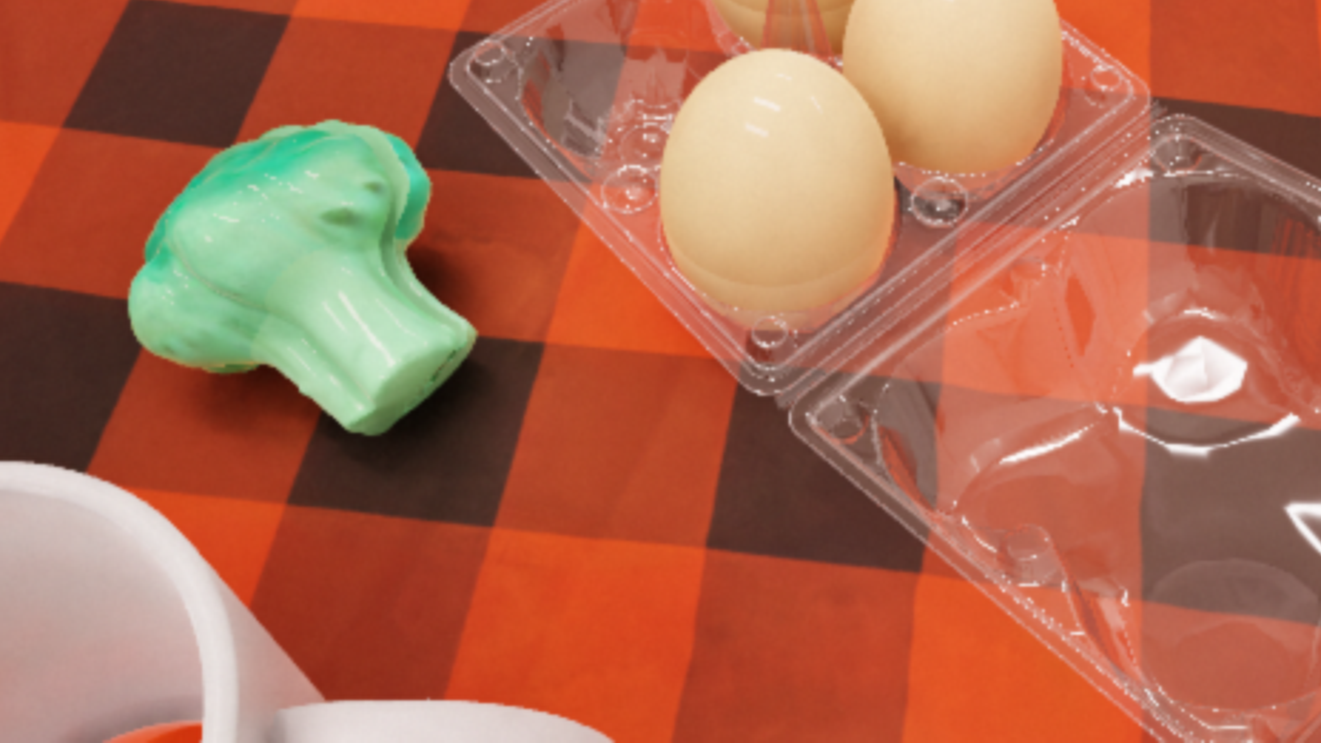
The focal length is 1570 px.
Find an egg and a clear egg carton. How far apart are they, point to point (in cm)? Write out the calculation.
Egg: at (790, 232), depth ≈ 27.8 cm
Clear egg carton: at (1268, 402), depth ≈ 30.3 cm
Difference in the image plane ≈ 9.7 cm
Depth difference = 30.3 - 27.8 = 2.5 cm
Distance = √(difference in the image plane² + depth difference²) = √(9.7² + 2.5²) = 10.0 cm
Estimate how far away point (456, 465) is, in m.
0.305
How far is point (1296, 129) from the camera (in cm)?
35.5
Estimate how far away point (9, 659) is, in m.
0.237
